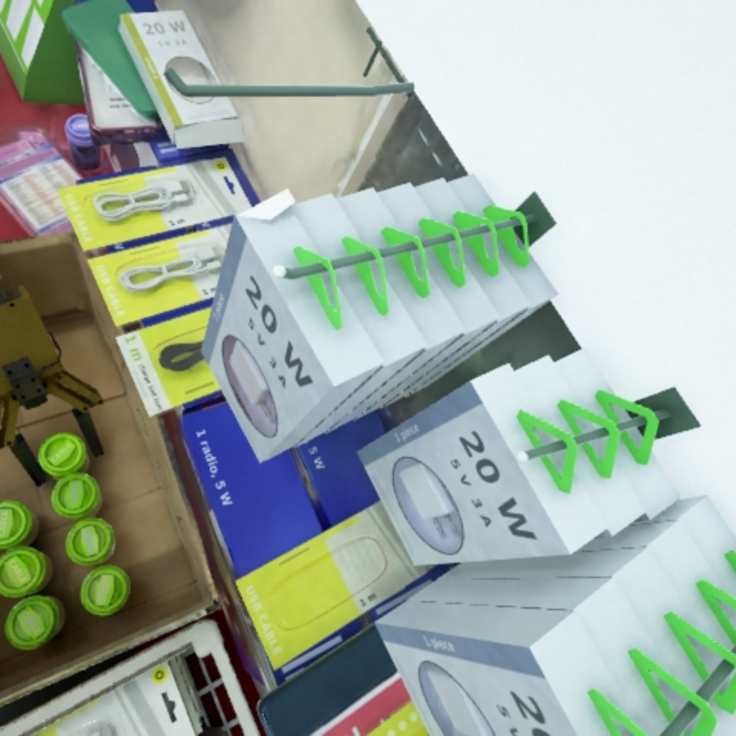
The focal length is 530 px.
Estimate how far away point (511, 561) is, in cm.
34.4
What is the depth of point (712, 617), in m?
0.26
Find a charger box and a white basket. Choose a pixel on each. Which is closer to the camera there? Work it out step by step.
Charger box: at (630, 450), depth ≈ 29.3 cm
White basket: at (207, 634), depth ≈ 51.2 cm
Comparison: 29.3 < 51.2
Closer: charger box
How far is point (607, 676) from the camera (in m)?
0.22
